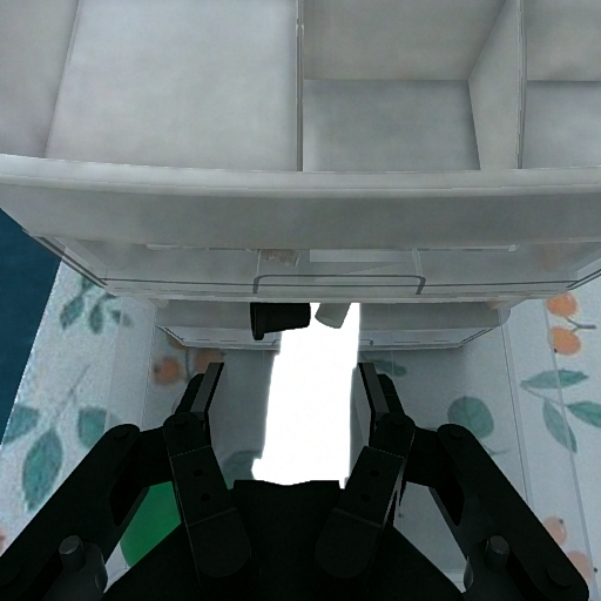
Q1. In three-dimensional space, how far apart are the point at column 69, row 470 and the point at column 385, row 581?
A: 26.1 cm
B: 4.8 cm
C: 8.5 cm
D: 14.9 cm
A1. A

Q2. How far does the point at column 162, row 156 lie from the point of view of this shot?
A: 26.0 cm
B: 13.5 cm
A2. B

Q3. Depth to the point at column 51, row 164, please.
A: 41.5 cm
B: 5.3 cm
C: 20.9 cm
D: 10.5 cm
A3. D

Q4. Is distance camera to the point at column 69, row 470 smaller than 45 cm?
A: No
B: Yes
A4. B

